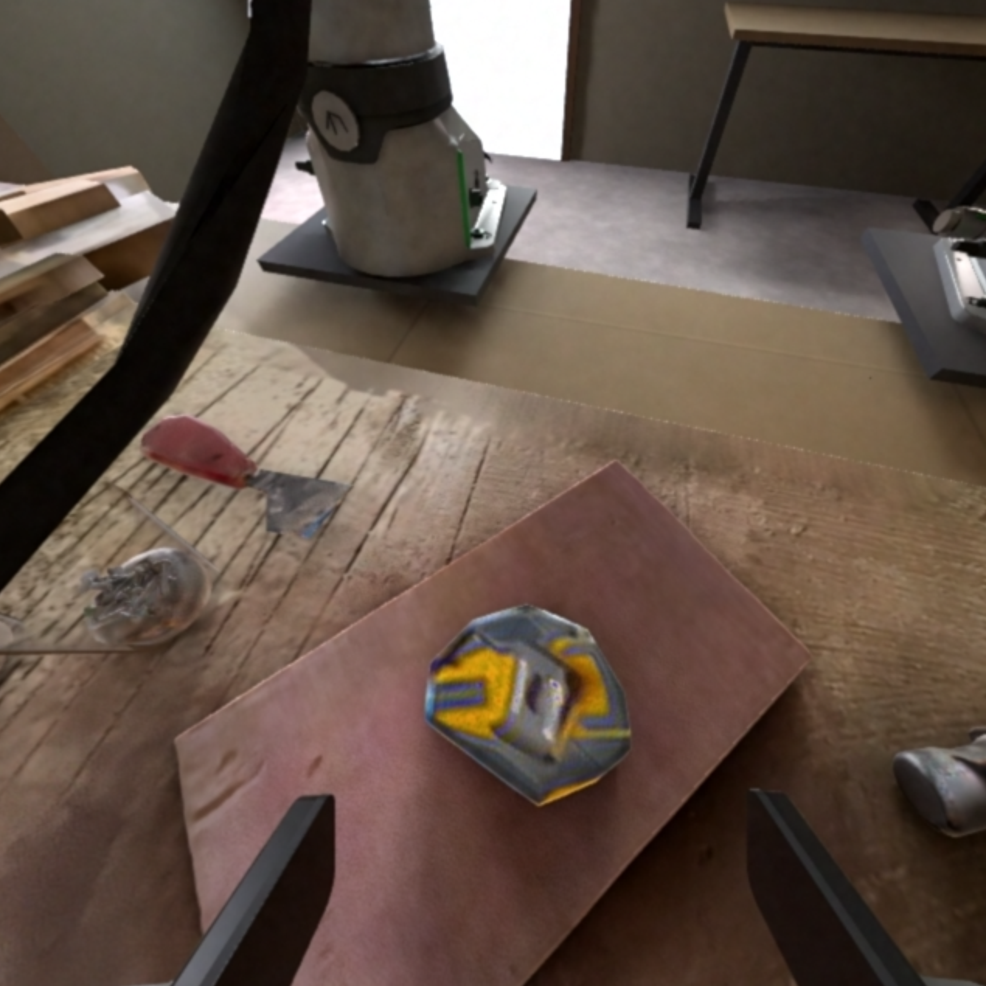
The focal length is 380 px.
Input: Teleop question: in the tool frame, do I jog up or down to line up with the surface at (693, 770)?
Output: down
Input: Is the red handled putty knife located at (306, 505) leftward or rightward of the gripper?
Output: left
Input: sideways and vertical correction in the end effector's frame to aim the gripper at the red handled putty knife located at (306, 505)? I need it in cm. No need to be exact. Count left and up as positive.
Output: 13, 5
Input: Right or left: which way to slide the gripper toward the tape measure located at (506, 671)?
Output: left
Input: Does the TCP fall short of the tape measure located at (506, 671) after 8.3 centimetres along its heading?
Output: no
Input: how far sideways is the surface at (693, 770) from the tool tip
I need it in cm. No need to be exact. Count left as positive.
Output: -6
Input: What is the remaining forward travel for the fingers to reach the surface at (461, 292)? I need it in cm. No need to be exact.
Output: 25
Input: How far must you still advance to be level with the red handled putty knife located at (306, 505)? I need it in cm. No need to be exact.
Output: 13
